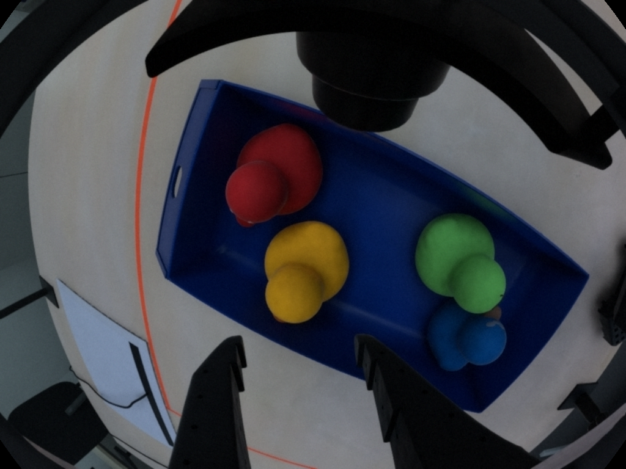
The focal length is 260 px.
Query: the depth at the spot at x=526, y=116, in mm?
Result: 11 mm
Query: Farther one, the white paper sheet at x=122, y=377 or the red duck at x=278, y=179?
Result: the white paper sheet
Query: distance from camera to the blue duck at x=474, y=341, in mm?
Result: 101 mm
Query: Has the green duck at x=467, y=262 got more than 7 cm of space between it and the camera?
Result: yes
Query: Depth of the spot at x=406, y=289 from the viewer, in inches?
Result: 5.5 in
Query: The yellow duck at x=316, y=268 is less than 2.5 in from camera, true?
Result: no
